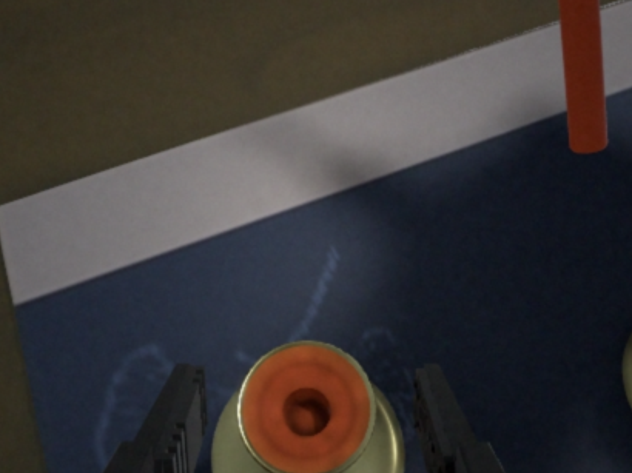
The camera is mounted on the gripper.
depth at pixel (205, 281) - 10 inches
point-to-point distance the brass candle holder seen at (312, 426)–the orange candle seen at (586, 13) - 6 inches
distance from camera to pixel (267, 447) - 6 inches
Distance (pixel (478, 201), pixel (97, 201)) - 6 inches
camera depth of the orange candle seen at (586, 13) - 7 inches
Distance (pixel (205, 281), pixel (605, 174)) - 7 inches
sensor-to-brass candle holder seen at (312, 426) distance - 7 inches
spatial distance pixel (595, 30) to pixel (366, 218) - 4 inches
